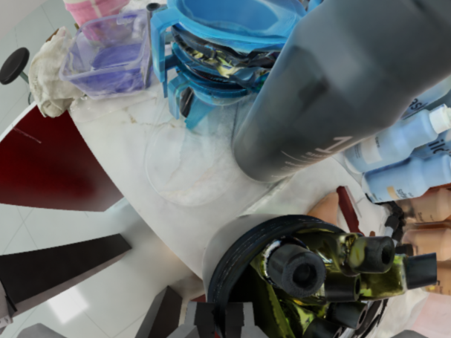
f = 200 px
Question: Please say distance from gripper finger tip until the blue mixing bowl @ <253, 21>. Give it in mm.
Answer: 267

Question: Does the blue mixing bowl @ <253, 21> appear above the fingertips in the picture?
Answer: yes

